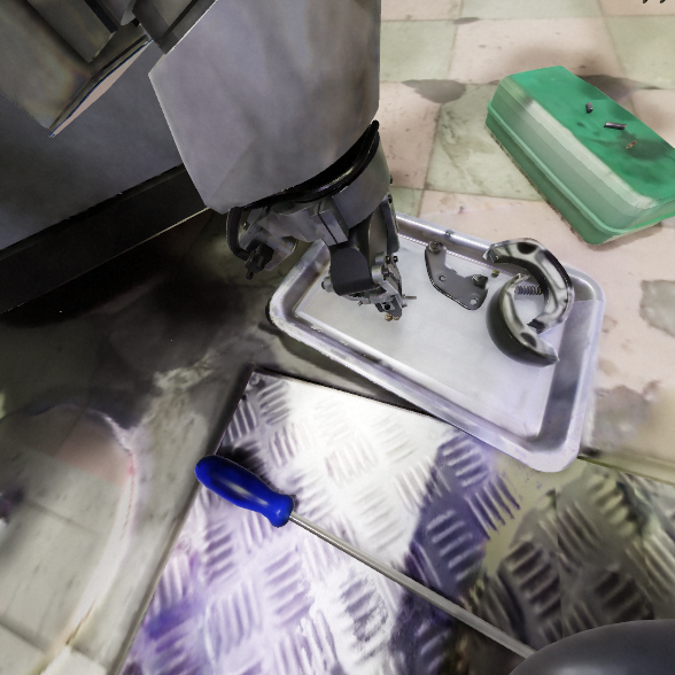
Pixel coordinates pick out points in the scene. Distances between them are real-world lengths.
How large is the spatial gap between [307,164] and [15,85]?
0.101 metres

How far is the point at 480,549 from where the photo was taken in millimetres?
172

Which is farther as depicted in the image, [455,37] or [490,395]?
[455,37]

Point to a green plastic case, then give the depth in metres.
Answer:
(591, 187), 0.246 metres

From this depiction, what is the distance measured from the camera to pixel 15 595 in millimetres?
199

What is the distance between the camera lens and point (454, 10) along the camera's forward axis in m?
0.561

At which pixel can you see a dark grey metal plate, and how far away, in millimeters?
[470, 292], 250 millimeters

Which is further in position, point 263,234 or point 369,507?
point 369,507

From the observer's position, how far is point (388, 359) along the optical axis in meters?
0.237

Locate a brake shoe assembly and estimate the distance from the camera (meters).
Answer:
(502, 313), 0.218 meters

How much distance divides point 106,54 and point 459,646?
0.358 meters

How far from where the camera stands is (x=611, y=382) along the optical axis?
208 mm

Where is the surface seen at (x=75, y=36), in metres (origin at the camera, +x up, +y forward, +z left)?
(0.089, 0.070, 0.078)

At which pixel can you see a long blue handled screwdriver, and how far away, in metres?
(211, 476), 0.190 metres

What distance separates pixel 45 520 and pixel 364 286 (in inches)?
14.12

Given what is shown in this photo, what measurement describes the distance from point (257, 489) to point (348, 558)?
90mm

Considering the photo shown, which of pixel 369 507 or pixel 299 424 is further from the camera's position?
pixel 299 424

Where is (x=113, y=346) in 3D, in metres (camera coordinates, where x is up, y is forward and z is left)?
(-0.011, 0.284, 0.271)

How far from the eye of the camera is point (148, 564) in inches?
7.71

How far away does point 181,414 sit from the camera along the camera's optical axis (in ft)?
0.793

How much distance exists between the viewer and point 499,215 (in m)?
0.299
